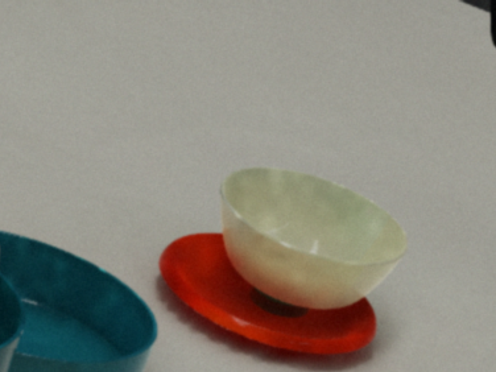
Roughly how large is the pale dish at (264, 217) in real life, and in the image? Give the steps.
Actual size ~ 7.8 cm
Opposite edges: (224, 242), (407, 242)
Size in the image = 407 - 224 = 183 px
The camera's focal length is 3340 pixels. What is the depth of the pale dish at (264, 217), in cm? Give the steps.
Distance = focal length * actual size / size in the image = 3340 * 7.8 / 183 = 142.4 cm
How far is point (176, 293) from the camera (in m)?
1.35
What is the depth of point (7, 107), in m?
1.50
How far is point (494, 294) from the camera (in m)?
1.49
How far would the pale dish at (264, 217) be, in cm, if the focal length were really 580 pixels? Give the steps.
Distance = focal length * actual size / size in the image = 580 * 7.8 / 183 = 24.7 cm
